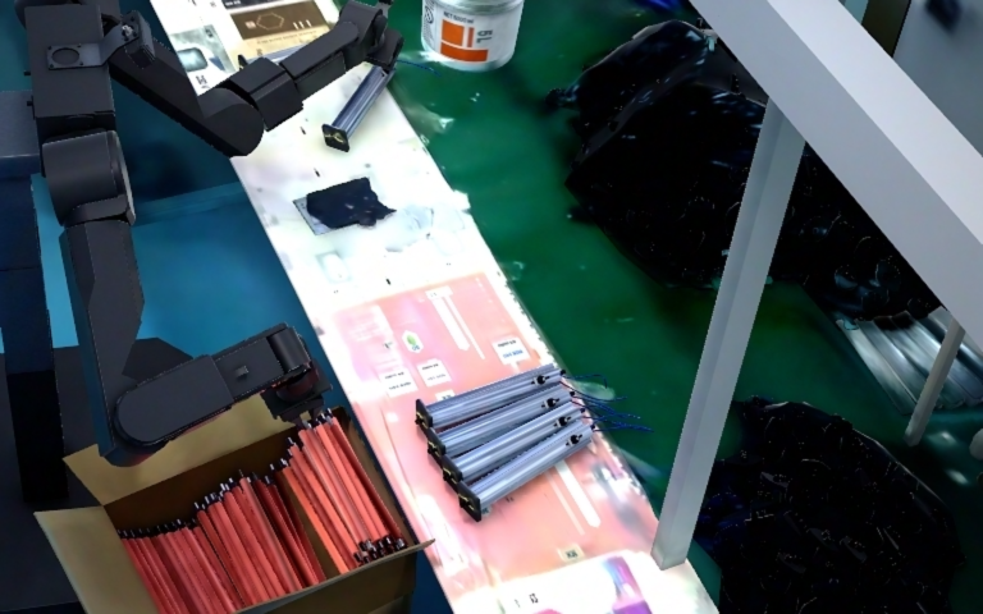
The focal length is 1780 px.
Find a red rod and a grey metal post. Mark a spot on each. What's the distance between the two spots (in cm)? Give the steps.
Red rod: at (329, 468), depth ≈ 276.4 cm
Grey metal post: at (713, 381), depth ≈ 234.7 cm
Difference across the image ≈ 56.7 cm
Depth difference = 276.4 - 234.7 = 41.7 cm
Straight-line distance = sqrt(difference across the image^2 + depth difference^2) = sqrt(56.7^2 + 41.7^2) = 70.4 cm
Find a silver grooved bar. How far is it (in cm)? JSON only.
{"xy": [488, 393], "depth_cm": 282.6}
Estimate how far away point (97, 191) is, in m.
2.488
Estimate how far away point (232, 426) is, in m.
2.831
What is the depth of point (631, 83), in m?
3.365
